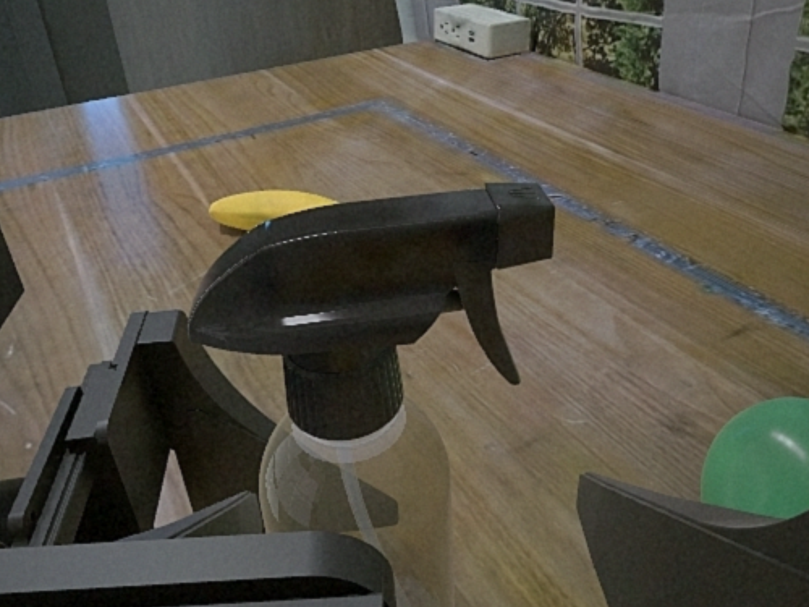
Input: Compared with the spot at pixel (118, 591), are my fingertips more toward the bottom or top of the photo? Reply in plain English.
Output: The fingertips are closer to the top edge than the spot at pixel (118, 591).
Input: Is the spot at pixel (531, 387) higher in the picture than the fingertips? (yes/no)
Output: Yes.
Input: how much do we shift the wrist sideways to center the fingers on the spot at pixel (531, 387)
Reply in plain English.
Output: The left/right displacement of the spot at pixel (531, 387) relative to the tool tip is 6.9 centimeters to the right.
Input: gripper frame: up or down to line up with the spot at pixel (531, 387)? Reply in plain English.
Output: In the gripper's frame, pointing straight at the spot at pixel (531, 387) requires the gripper to move down.
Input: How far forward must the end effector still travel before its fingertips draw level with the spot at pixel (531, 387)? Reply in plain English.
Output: Depth-wise, along the approach, the spot at pixel (531, 387) lies in front of the fingers by 16.9 centimeters.
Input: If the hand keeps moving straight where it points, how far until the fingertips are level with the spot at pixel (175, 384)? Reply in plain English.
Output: For the fingertips to be even with the spot at pixel (175, 384), the arm must advance 7.0 centimeters.
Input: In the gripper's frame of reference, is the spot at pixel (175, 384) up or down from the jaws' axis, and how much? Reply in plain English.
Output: The TCP, moving up or down in the gripper's frame to center on the spot at pixel (175, 384), needs to go 2.6 centimeters down.
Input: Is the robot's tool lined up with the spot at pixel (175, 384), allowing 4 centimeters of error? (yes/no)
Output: No
